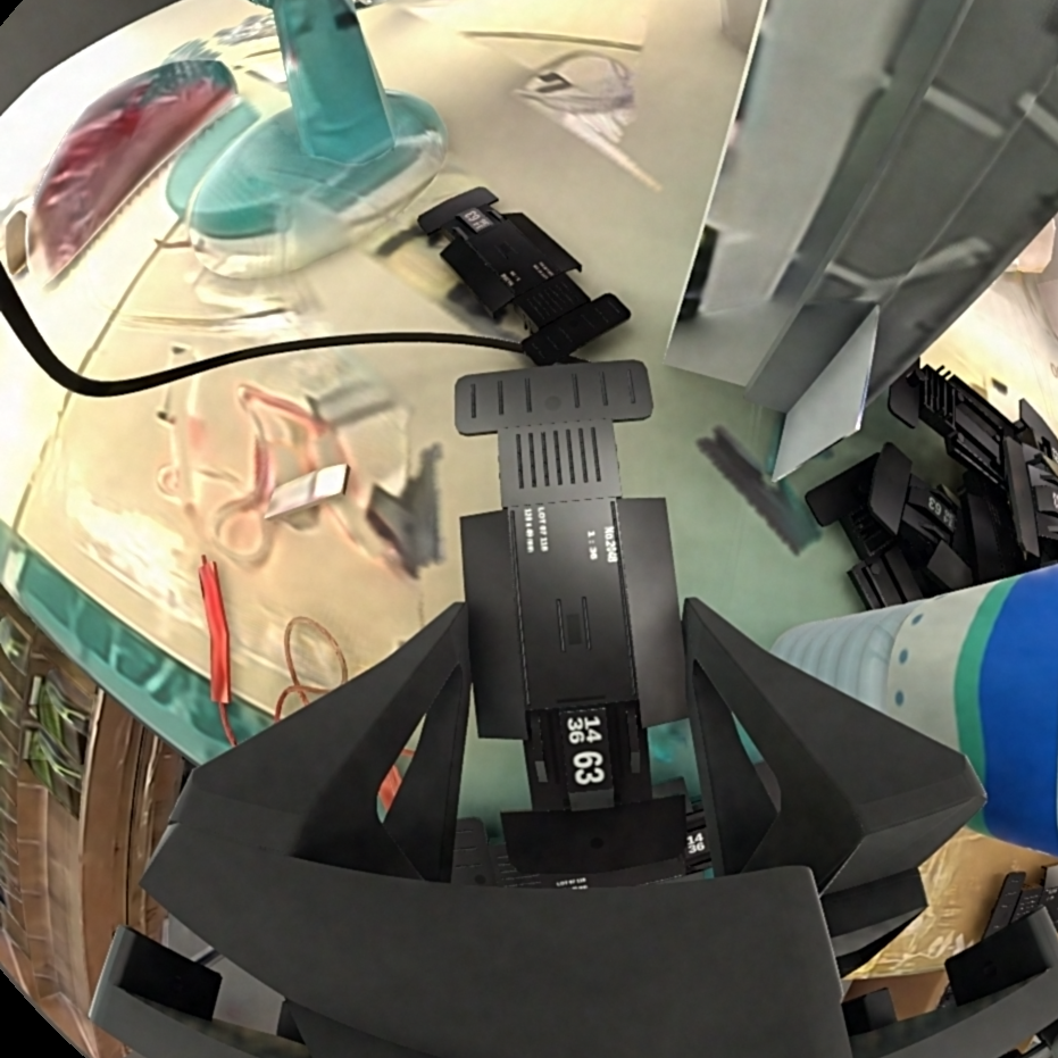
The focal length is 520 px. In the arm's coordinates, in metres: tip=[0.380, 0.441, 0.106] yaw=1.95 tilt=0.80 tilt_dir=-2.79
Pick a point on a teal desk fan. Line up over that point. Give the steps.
Teal desk fan: at (333, 159)
Where the gripper would land: (572, 633)
Gap right in the picture: about -0.131 m
Gap up in the picture: about 0.245 m
Picture right, in the arm's axes = (cos(yaw), sin(yaw)) = (cos(1.95), sin(1.95)) = (-0.370, 0.929)
Picture up, in the arm's axes = (-sin(yaw), cos(yaw)) = (-0.929, -0.370)
Move = gap right * picture right + gap up * picture up = -0.131 * (-0.370, 0.929) + 0.245 * (-0.929, -0.370) = (-0.179, -0.212) m
Goal = tip + move = (0.380, 0.441) + (-0.179, -0.212) = (0.201, 0.229) m
Length of the move = sqrt((-0.179)^2 + (-0.212)^2) = 0.277 m
Lined up before the move (within 0.02 m)? 0.277 >= 0.02, so no
